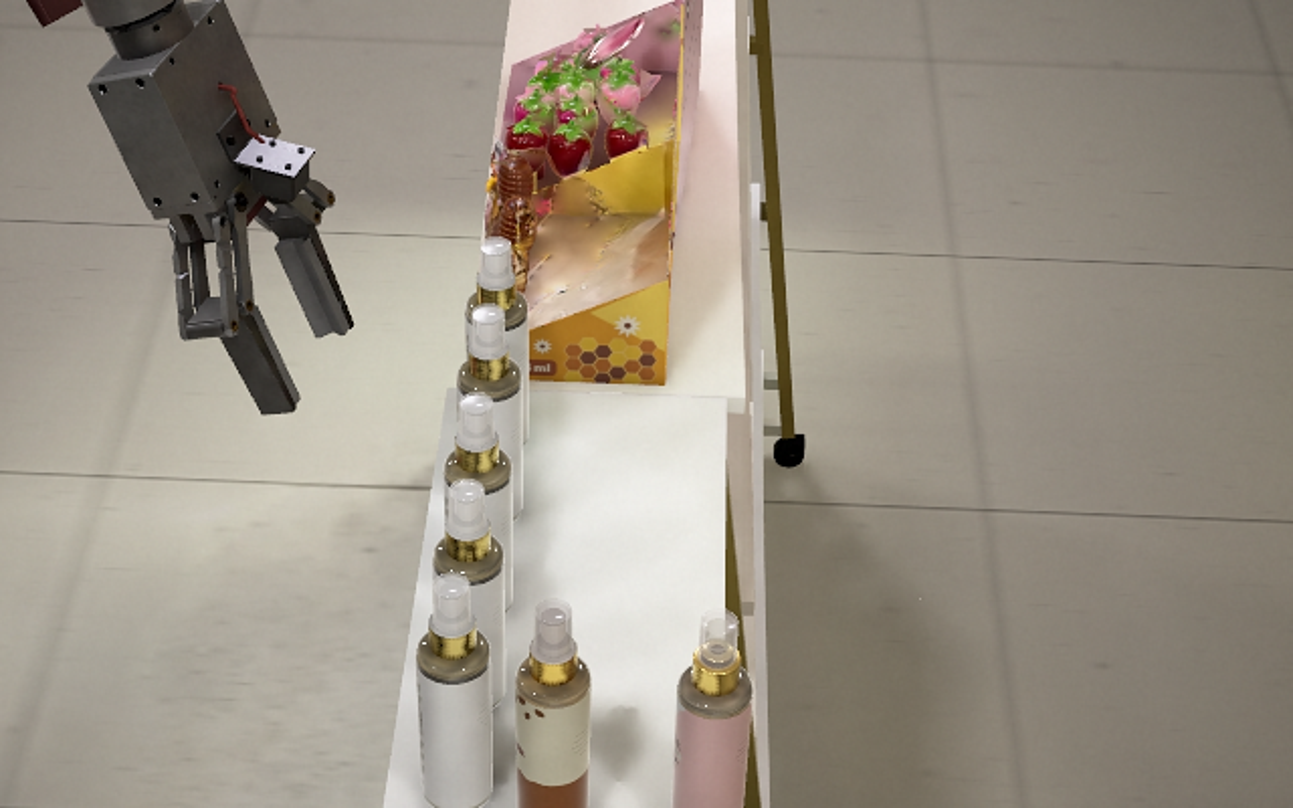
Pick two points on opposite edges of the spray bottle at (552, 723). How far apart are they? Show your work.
Real size ≈ 4.1 cm
Edge pixels: (515, 723), (589, 723)
Apparent size = 589 - 515 = 74 px
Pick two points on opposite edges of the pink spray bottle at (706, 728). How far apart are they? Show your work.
Real size ≈ 4.1 cm
Edge pixels: (675, 726), (749, 731)
Apparent size = √((749 - 675)² + (731 - 726)²) = 74 px
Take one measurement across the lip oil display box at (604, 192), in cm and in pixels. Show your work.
Real size ≈ 10.2 cm
Edge pixels: (543, 189), (676, 196)
Apparent size = √((676 - 543)² + (196 - 189)²) = 133 px
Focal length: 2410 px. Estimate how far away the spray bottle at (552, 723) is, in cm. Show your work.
Distance = focal length × real size / apparent size = 2410 × 4.1 / 74 = 133.5 cm
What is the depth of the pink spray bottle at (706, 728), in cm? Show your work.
Distance = focal length × real size / apparent size = 2410 × 4.1 / 74 = 133.5 cm
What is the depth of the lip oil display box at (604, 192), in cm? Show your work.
Distance = focal length × real size / apparent size = 2410 × 10.2 / 133 = 184.8 cm
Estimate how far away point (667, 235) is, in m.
1.840
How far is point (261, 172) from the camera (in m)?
1.237
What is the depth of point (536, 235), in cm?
183.6
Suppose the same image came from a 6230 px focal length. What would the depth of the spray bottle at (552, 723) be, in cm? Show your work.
Distance = focal length × real size / apparent size = 6230 × 4.1 / 74 = 345.2 cm
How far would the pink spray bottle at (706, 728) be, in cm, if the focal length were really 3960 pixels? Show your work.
Distance = focal length × real size / apparent size = 3960 × 4.1 / 74 = 219.4 cm
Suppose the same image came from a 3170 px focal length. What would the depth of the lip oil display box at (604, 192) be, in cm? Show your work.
Distance = focal length × real size / apparent size = 3170 × 10.2 / 133 = 243.1 cm
